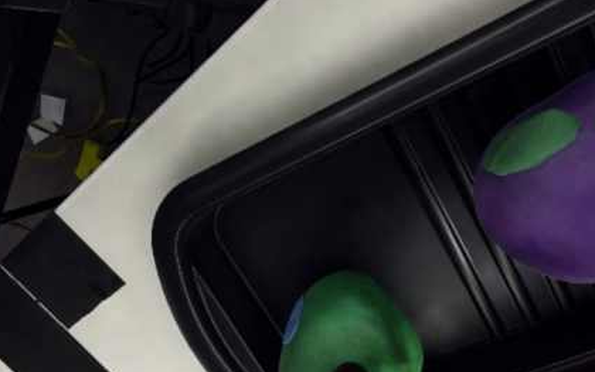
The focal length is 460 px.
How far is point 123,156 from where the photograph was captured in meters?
0.24

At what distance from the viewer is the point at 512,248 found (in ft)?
0.48

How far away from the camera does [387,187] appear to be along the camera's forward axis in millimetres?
204

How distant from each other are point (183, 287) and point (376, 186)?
95 mm

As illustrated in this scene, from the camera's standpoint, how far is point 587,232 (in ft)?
0.40

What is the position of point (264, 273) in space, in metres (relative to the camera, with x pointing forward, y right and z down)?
(0.237, -0.014, 0.044)

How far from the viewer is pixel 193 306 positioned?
219 millimetres

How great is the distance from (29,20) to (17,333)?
0.577 ft

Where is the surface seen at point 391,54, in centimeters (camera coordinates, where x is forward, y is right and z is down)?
(19.0, 4.1, -5.6)

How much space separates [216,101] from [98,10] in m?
0.99

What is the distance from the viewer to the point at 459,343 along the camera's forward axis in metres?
0.22

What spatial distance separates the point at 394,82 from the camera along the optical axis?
6.42 inches

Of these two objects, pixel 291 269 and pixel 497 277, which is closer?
pixel 497 277

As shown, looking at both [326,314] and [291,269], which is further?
[291,269]

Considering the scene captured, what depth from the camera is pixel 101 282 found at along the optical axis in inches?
10.68

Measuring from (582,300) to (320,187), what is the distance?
13.5 centimetres
